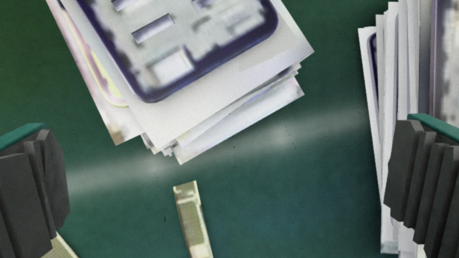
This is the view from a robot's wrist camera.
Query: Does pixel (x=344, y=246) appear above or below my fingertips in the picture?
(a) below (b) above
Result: a
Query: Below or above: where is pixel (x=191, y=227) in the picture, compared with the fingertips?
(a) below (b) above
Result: a
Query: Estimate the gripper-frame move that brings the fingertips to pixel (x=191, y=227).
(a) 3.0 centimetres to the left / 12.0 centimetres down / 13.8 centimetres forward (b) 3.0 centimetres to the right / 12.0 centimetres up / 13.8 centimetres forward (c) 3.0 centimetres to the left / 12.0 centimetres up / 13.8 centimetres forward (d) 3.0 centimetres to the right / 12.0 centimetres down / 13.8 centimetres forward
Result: a
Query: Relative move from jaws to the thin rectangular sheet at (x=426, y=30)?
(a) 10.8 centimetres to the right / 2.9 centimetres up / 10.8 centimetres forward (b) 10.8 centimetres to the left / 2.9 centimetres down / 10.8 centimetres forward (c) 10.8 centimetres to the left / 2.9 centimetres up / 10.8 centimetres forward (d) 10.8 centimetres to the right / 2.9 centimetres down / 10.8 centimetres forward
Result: a
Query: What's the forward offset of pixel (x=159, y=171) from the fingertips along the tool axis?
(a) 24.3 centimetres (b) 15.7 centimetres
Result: b
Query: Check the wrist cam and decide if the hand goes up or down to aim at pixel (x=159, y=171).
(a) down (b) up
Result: a
